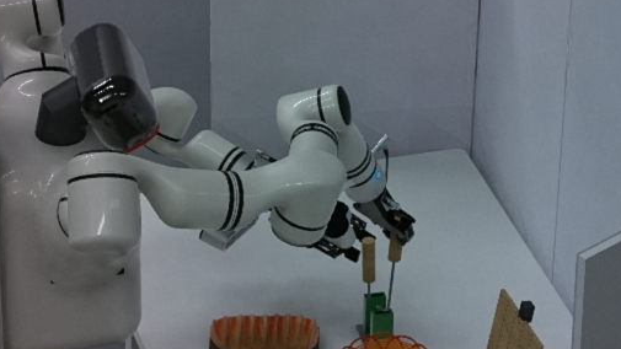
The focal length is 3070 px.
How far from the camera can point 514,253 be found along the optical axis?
441.7cm

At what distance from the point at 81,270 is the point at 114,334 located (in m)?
0.15

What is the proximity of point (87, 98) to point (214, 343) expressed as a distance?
2.195ft

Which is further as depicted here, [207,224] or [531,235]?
[531,235]

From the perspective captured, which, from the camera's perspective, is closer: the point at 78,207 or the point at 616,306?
the point at 616,306

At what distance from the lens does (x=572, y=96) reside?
13.664ft

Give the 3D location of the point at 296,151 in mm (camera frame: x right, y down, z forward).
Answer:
(-16, -27, 3683)

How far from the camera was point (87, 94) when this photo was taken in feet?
11.90

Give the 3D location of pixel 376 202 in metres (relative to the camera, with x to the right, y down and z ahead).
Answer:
(0.086, 0.036, 3.957)

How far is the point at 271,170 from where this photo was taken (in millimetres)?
3583

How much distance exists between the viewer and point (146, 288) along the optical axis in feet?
14.21

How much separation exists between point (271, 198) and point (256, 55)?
101.6cm

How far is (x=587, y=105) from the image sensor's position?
4115 mm

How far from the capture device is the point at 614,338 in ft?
10.42

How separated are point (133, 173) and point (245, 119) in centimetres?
111.9

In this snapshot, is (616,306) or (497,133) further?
(497,133)

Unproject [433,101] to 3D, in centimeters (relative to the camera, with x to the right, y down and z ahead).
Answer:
(18.6, -11.0, 464.1)

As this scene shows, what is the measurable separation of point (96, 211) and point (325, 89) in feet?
1.43

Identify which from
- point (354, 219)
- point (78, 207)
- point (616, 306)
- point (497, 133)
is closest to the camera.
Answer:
point (616, 306)

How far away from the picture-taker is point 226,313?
14.034 feet

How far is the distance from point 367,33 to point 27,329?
1.02 m

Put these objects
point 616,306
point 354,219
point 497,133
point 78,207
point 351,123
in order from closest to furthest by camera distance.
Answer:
point 616,306 → point 78,207 → point 351,123 → point 354,219 → point 497,133

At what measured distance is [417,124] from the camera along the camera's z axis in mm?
4658
